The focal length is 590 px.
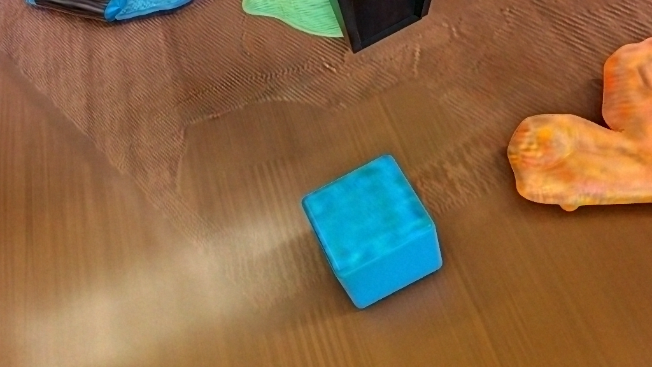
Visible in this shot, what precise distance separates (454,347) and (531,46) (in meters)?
0.113

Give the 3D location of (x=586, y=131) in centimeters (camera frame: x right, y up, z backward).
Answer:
(7.7, 1.5, -17.3)

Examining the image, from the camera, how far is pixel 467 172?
0.194m

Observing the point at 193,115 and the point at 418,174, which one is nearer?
the point at 418,174

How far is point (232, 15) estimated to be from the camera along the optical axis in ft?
0.852

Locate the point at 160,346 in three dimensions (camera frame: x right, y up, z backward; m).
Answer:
(-0.054, -0.053, -0.191)

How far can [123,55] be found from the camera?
10.42 inches

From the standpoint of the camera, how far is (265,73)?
238mm

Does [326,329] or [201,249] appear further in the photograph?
[201,249]

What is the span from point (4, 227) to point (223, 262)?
9.8 centimetres

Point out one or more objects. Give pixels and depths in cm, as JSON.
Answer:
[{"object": "blue block", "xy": [360, 218], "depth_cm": 16.2}]

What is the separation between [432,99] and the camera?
0.695 ft

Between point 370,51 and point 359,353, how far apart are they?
0.117 meters

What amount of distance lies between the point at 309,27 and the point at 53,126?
0.461 feet

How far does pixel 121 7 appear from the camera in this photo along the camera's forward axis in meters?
0.275

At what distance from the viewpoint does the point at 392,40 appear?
230 millimetres

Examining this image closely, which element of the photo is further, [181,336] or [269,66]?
[269,66]

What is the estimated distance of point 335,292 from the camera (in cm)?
18.5
